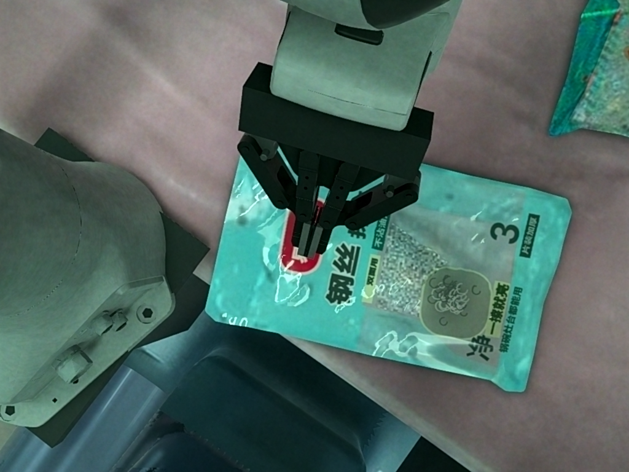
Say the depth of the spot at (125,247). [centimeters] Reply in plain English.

About 38.8 cm from the camera.

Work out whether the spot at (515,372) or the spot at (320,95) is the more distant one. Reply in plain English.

The more distant is the spot at (515,372).

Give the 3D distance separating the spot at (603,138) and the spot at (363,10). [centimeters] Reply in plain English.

That's roughly 40.2 cm.

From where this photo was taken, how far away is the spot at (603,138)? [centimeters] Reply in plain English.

Around 49.0 cm.

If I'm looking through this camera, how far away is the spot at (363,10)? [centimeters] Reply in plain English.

16.9 cm from the camera.

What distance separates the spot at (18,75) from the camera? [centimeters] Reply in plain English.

About 48.8 cm.

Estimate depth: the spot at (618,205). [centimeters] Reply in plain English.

48.4 cm.

